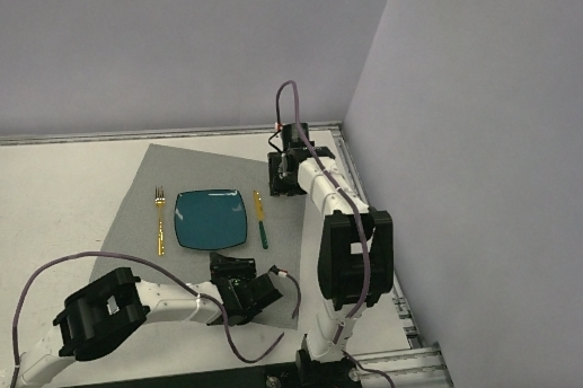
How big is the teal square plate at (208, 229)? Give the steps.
Physical size ~ 19.1 cm
Opposite edges: (173, 219), (246, 219)
Apparent size = 246 - 173 = 73 px
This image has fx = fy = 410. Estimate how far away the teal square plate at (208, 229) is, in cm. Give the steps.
Distance = focal length * physical size / apparent size = 410 * 19.1 / 73 = 107.3 cm
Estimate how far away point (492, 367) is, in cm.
74.2
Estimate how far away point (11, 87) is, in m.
1.13
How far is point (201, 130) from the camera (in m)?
1.33
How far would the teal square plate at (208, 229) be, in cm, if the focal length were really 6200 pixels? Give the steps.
Distance = focal length * physical size / apparent size = 6200 * 19.1 / 73 = 1622.2 cm
